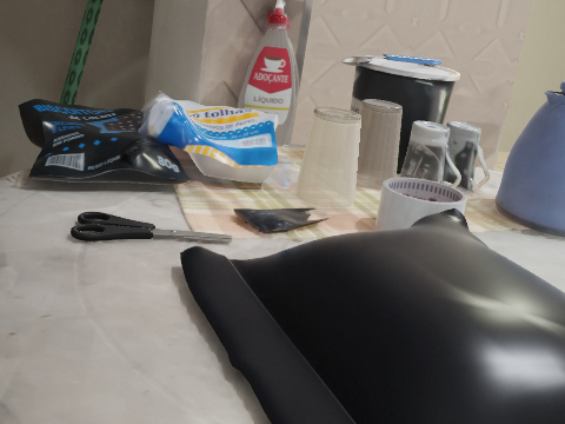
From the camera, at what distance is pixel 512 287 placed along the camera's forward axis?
0.50 metres

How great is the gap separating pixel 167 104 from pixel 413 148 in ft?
1.01

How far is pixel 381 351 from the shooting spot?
1.443 ft

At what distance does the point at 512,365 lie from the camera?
1.379ft

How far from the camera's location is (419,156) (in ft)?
3.05

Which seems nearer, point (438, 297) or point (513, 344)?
point (513, 344)

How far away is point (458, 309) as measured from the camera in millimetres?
456

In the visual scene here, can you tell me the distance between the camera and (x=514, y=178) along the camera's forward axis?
86.8 centimetres

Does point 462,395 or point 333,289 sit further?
point 333,289

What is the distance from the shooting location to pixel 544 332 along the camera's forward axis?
1.470ft

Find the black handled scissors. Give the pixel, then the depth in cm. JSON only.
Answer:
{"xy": [134, 229], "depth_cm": 67.2}

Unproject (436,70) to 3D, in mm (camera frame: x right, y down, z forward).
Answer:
(215, -199, 1042)

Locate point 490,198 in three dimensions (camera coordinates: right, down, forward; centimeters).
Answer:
(26.9, -1.8, 96.0)

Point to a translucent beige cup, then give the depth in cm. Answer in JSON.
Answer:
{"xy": [320, 159], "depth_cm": 81.7}

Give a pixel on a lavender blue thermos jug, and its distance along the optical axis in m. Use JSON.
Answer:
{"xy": [557, 174], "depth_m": 0.826}

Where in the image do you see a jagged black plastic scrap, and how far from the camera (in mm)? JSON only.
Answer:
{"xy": [286, 224], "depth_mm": 733}

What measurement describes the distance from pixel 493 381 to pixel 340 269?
0.14 metres

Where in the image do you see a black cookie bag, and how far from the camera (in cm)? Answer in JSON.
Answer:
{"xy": [72, 147], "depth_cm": 79.9}

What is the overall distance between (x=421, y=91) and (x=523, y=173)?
0.19 metres

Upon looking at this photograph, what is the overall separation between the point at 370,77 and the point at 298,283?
1.692ft

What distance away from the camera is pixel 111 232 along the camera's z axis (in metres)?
0.66

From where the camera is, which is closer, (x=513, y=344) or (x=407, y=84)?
(x=513, y=344)
